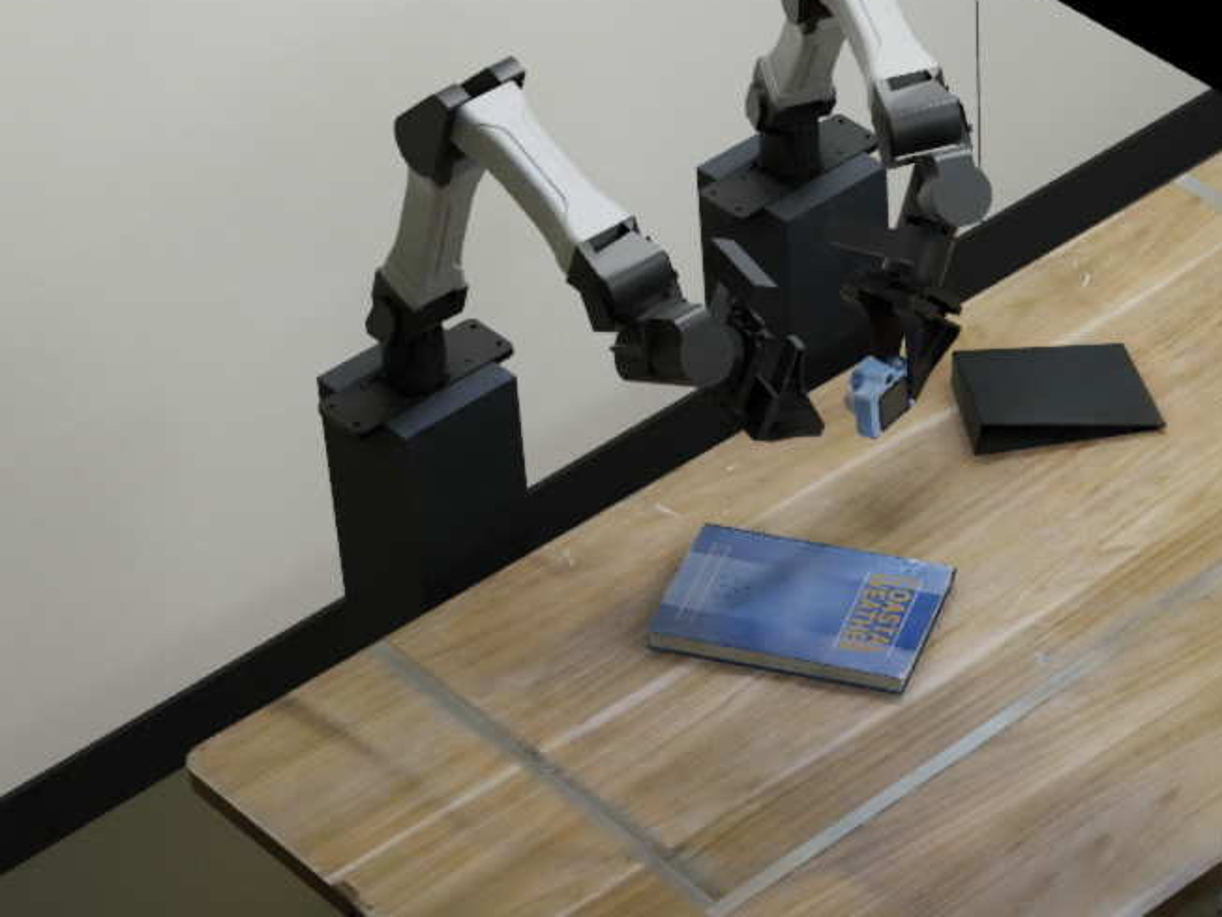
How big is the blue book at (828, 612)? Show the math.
Actual size ≈ 24.7 cm
Edges: (671, 583), (931, 631)
Size in pixels = √((931 − 671)² + (631 − 583)²) = 264 px
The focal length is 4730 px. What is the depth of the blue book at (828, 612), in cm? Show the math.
Distance = focal length × actual size ÷ size in pixels = 4730 × 24.7 ÷ 264 = 442.5 cm
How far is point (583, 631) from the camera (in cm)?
433.4
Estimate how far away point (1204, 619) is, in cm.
430.2
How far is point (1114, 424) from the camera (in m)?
4.508
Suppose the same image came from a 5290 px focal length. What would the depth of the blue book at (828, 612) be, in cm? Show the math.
Distance = focal length × actual size ÷ size in pixels = 5290 × 24.7 ÷ 264 = 494.9 cm
